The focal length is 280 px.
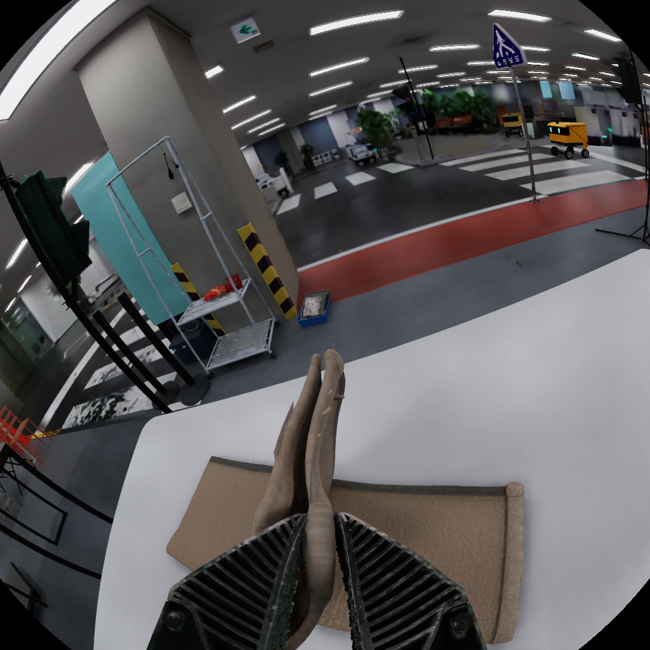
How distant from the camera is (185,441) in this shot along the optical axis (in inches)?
16.57

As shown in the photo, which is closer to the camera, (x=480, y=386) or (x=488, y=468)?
(x=488, y=468)

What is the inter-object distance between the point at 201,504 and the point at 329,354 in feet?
1.03

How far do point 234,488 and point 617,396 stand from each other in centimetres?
49.4

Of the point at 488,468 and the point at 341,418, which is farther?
the point at 341,418

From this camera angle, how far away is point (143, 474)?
38.6 centimetres

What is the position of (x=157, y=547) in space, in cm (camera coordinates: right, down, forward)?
(-23.9, 31.8, 26.7)

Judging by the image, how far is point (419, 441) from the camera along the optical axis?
0.29 meters

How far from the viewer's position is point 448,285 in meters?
1.80

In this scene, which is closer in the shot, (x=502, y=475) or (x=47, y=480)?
(x=502, y=475)

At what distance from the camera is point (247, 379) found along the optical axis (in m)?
1.81

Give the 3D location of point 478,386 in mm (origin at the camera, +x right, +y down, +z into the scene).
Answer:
(193, 77, 317)

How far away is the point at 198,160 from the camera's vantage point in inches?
58.07

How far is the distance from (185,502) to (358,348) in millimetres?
1401

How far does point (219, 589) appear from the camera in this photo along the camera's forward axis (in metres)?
0.05

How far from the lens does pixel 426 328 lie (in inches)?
61.84

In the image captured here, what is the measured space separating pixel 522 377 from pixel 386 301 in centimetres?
165.8
